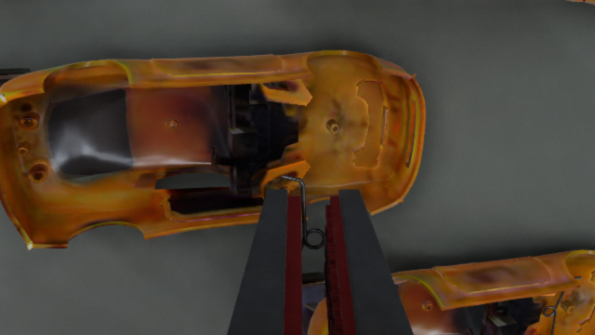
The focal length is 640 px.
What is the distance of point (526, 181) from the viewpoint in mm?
232

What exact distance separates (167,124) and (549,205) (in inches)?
5.55

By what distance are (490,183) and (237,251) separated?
0.319ft

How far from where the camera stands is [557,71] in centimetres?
21.5

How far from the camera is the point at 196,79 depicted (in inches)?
7.19

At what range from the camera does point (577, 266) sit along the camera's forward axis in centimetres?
24.3

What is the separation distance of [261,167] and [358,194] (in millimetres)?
79

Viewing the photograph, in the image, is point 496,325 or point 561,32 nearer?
point 561,32

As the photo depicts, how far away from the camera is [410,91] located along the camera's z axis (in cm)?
20.7

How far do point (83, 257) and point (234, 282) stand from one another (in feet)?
0.193

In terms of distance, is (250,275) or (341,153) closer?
(250,275)

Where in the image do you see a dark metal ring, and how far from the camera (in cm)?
(305, 235), 14.8 cm

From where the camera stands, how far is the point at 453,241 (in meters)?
0.243

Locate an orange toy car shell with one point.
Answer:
(137,140)

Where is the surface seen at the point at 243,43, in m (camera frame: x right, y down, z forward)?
(-0.018, -0.041, 0.211)

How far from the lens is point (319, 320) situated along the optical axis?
21.1 centimetres

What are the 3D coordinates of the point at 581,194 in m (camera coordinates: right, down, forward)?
(0.104, 0.010, 0.234)

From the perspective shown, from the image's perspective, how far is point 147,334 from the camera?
0.262 m
